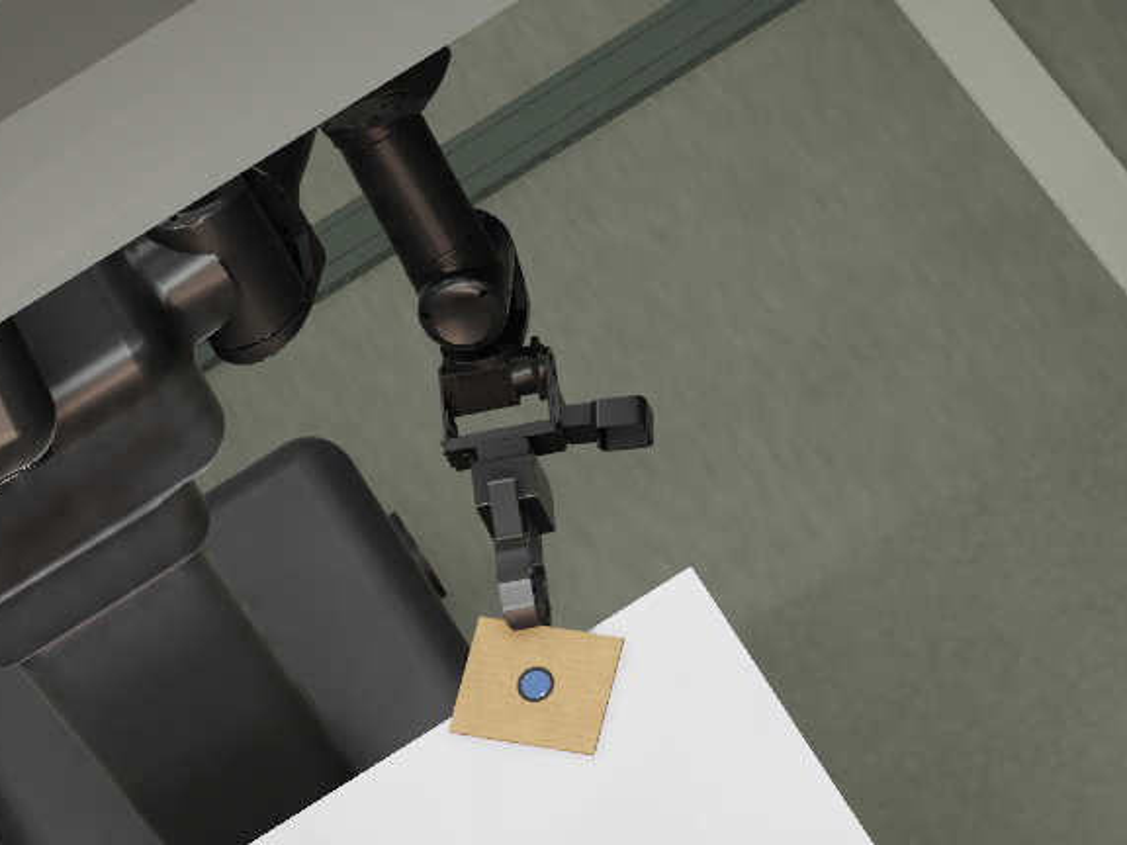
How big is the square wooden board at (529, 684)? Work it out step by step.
Actual span ~ 12.6 cm
Edges: (464, 674), (609, 697)
Span in the image = sqrt((609 - 464)**2 + (697 - 674)**2) = 147 px
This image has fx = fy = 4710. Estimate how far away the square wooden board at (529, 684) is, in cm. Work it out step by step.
Depth = focal length * actual span / span in the image = 4710 * 12.6 / 147 = 403.7 cm
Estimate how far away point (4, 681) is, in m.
4.476
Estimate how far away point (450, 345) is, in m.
3.947
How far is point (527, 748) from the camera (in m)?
3.858
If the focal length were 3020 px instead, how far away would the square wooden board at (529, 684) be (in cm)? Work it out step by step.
Depth = focal length * actual span / span in the image = 3020 * 12.6 / 147 = 258.9 cm
